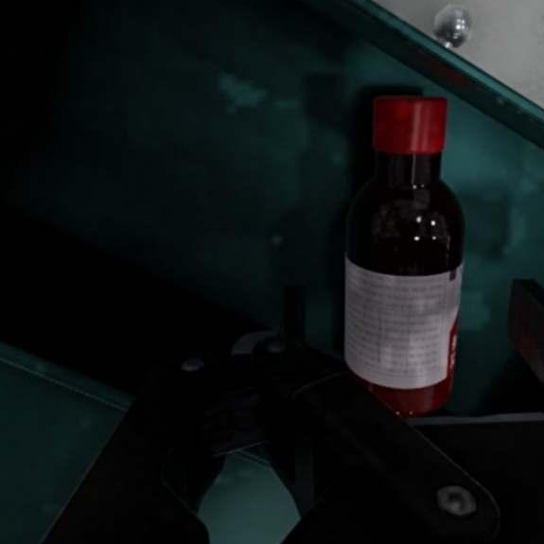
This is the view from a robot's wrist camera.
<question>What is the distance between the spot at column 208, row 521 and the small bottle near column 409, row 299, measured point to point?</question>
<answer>I get 100 millimeters.</answer>
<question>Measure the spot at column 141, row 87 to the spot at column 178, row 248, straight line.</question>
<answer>Looks like 64 millimeters.</answer>
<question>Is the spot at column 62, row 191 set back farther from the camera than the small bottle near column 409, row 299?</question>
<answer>yep</answer>
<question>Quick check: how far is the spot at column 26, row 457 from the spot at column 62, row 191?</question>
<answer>Roughly 96 millimeters in a straight line.</answer>
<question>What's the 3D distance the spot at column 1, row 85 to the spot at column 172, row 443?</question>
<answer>About 130 millimeters apart.</answer>
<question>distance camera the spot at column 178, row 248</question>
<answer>212 millimeters or so.</answer>
